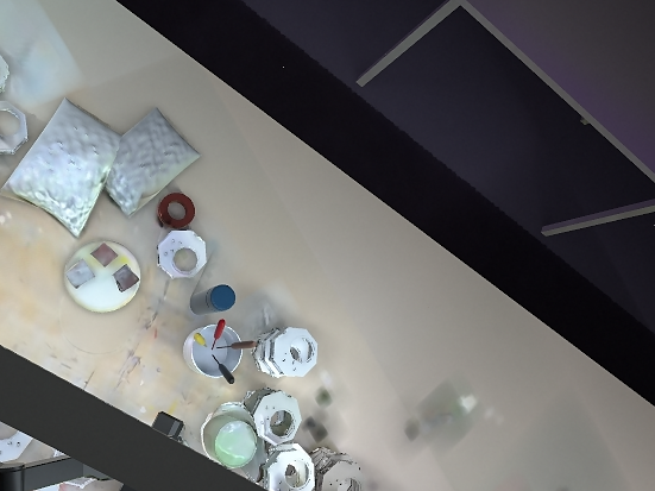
Input: Estimate the distance that separates the point at <508, 4> and the white round disc at pixel <102, 301>. In feet, please.
Output: 5.9
Input: I'd like the distance from the camera to the white round disc at pixel <102, 301>. In feet, please.
Output: 4.1
Input: Could you estimate how far the point at <268, 461> is from the camera (feet)?
Output: 4.1
Input: What's nearer the camera in this picture, the point at <163, 384> or the point at <508, 4>?
Output: point at <163, 384>
